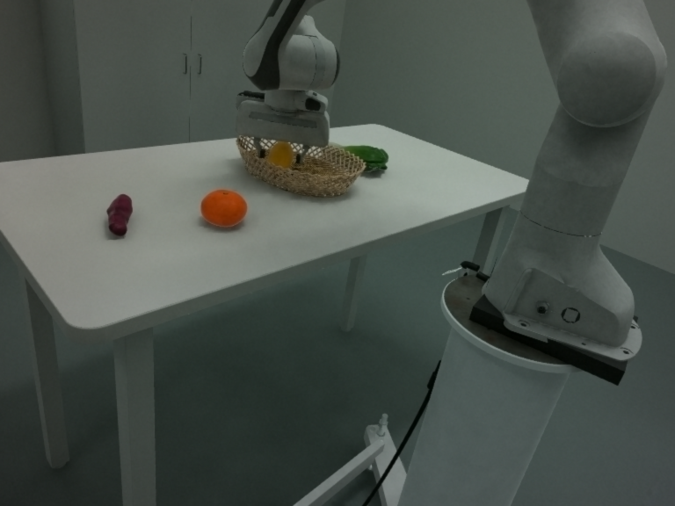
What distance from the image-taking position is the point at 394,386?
5.634ft

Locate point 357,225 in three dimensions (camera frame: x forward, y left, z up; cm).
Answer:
(96.3, -3.7, 5.1)

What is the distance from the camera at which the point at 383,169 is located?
129.6 centimetres

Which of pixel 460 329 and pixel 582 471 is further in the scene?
pixel 582 471

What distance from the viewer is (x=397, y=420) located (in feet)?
5.183

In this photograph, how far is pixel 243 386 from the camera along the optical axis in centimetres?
161.0

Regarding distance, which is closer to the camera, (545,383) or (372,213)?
(545,383)

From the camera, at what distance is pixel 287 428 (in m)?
1.488

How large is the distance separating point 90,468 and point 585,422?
4.860 ft

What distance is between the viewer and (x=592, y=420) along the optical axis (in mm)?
1710

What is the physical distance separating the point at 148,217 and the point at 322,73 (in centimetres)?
40.3

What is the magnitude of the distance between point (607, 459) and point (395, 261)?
1253mm

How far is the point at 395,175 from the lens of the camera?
127.1cm

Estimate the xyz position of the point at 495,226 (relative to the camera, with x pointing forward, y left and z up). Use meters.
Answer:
(1.401, -0.426, 0.072)

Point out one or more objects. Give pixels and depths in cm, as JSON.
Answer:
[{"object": "orange fruit", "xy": [216, 204], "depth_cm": 84.2}]

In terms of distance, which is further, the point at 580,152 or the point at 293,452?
the point at 293,452

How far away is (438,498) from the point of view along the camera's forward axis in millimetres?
871

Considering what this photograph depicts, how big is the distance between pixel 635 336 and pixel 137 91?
8.782 ft
